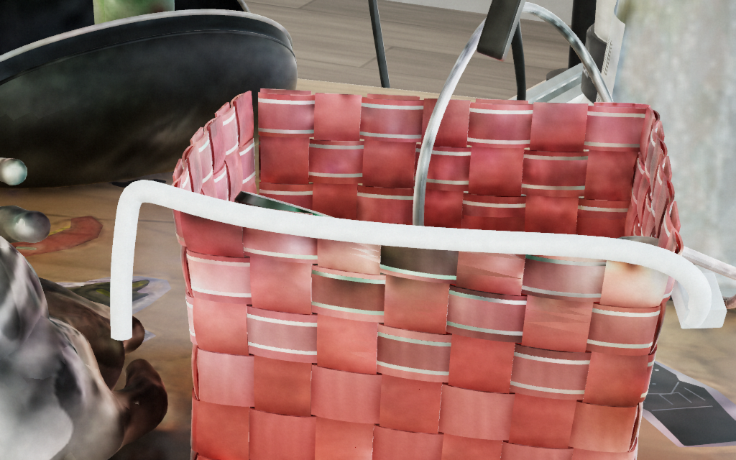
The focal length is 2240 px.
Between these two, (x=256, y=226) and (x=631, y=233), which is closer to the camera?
(x=256, y=226)

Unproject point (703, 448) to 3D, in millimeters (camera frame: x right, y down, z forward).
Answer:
(98, 64, 658)

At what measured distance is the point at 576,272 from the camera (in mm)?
564

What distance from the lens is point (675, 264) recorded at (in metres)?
0.556

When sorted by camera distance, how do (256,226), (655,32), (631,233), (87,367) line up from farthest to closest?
1. (655,32)
2. (631,233)
3. (87,367)
4. (256,226)

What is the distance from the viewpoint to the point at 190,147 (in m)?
0.621

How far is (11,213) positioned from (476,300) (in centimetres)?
15.6

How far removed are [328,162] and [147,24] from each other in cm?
17.7

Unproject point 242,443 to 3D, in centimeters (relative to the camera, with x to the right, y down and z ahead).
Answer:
(-3.4, 5.7, 60.3)

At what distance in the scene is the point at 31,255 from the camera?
78.2 centimetres

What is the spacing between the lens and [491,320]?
1.882 ft

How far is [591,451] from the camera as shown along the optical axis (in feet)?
1.925

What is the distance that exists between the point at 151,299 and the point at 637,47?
185 millimetres

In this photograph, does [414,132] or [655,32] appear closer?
[414,132]

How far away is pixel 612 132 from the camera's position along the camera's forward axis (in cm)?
68.3

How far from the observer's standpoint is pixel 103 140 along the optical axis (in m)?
0.840

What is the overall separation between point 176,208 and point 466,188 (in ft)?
0.478

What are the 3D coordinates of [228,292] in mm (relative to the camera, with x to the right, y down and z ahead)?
(-36, 16, 584)

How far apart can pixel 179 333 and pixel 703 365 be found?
0.168 metres

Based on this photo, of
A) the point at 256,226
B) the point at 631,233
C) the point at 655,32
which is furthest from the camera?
the point at 655,32

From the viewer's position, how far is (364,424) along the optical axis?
23.40 inches

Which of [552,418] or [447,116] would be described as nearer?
[552,418]

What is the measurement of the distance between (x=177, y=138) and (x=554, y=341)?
12.43 inches
